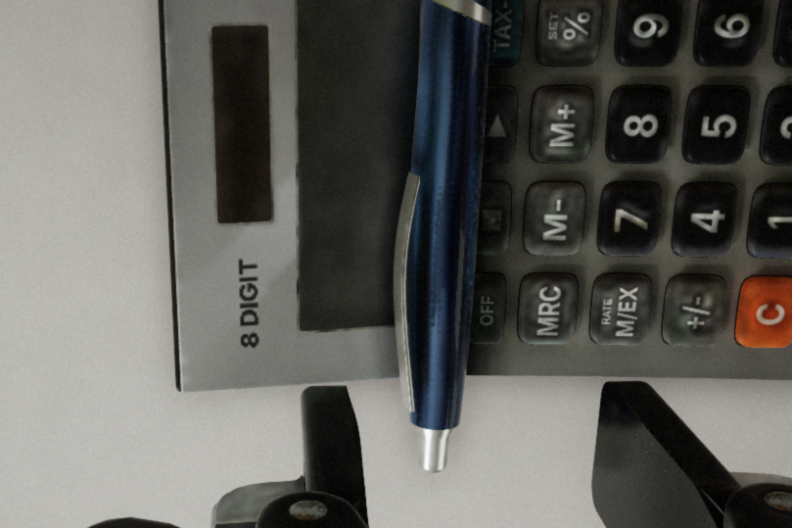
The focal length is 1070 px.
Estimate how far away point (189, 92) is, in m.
0.192
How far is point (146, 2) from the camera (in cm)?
21.6
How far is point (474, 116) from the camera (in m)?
0.189
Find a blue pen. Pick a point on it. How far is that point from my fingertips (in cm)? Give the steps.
Where the fingertips would meet: pixel (468, 435), depth ≈ 16.8 cm
Blue pen: pixel (434, 311), depth ≈ 19.9 cm
Forward = object depth - fingertip depth = 19.9 - 16.8 = 3.1 cm
Right of the fingertips ≈ -0.1 cm
Down from the fingertips ≈ -2.0 cm
Straight-line distance = sqrt(forward^2 + right^2 + down^2) = sqrt(3.1^2 + (-0.1)^2 + (-2.0)^2) = 3.7 cm
